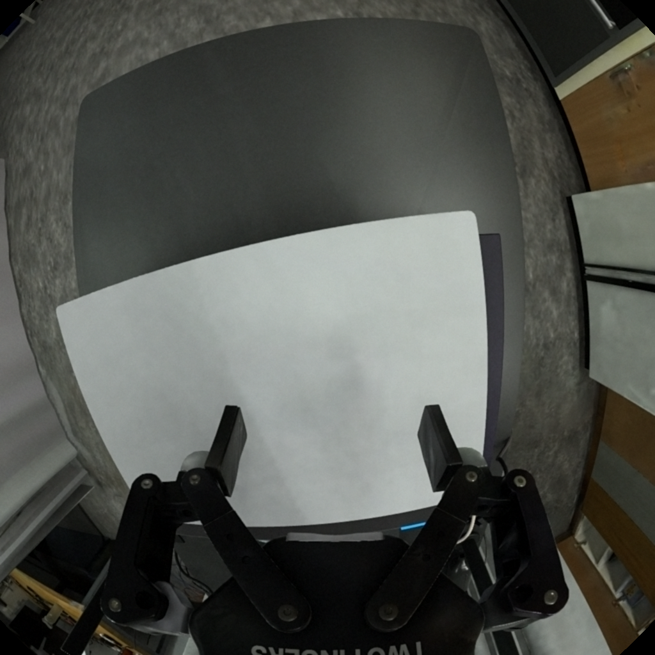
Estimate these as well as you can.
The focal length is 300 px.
Input: How far must the end effector travel sideways and vertically to aim directly at point 199,307?
Options: 9cm to the left and 3cm down | 9cm to the left and 3cm up | 9cm to the right and 3cm up | 9cm to the right and 3cm down
Output: 9cm to the left and 3cm up
Input: What two moves in the plane at right angles to the fingers would put the TCP in line with point 272,199?
Options: 6cm to the left and 8cm up | 6cm to the left and 8cm down | 6cm to the right and 8cm down | 6cm to the right and 8cm up
Output: 6cm to the left and 8cm up
Input: From fingertips to point 326,390, what's the distance?
Options: 10cm | 5cm
Output: 5cm
Input: What's the remaining forward stroke to point 199,307?
Options: 6cm | 10cm
Output: 6cm
